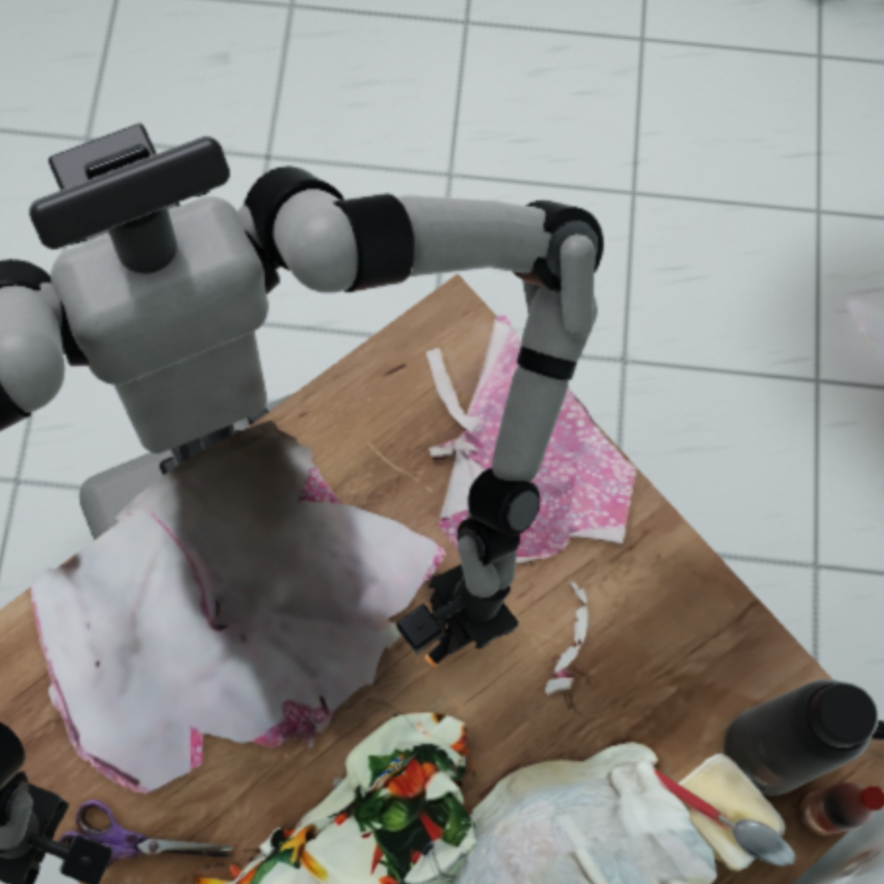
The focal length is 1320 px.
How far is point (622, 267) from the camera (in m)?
2.750
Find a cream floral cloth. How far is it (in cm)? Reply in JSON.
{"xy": [415, 797], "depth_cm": 158.9}
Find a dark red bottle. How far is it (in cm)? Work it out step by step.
Pixel: (824, 807)
Edges: (838, 783), (848, 829)
Size in pixels = √((848 - 838)² + (829 - 783)²) = 47 px
Physical size ≈ 5.3 cm
Distance = focal length · physical size / size in pixels = 1320 · 5.3 / 47 = 148.9 cm
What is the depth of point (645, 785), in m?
1.550
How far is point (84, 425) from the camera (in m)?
2.633
